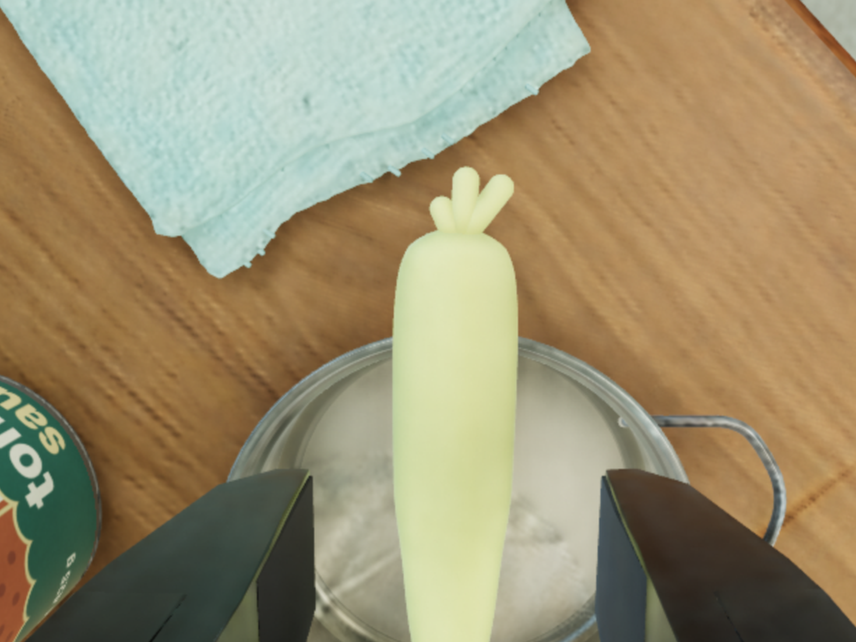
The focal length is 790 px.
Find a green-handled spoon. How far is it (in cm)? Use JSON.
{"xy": [433, 451], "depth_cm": 13.8}
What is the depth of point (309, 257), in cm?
17.8
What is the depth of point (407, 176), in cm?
17.4
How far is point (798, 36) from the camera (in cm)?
16.8
